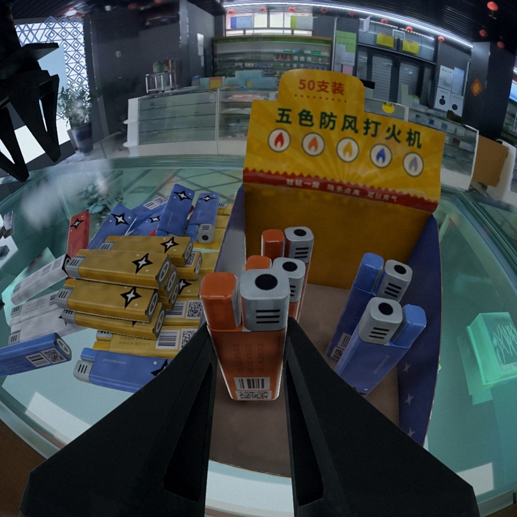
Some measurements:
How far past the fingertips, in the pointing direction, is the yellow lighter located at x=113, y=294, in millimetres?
53
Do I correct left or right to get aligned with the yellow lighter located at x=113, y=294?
left
